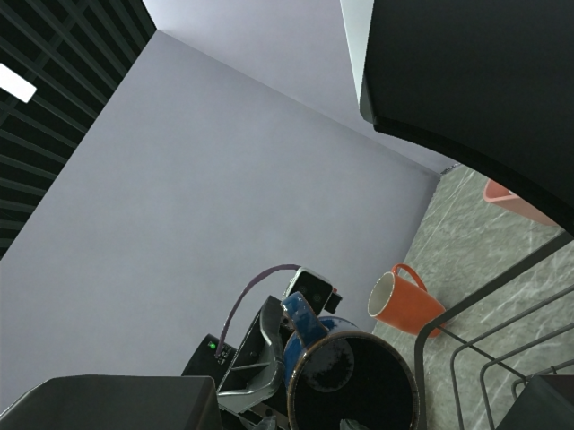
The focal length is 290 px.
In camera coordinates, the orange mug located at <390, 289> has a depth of 519 mm.
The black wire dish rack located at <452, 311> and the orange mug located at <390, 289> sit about 247 mm from each other.
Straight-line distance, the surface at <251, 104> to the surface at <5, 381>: 882 mm.
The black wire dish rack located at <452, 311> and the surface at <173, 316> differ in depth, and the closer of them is the black wire dish rack located at <452, 311>.
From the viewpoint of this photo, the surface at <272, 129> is 782 mm away.
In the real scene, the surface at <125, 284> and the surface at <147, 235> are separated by 129 mm, point to point.
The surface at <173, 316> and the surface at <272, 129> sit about 544 mm from each other.
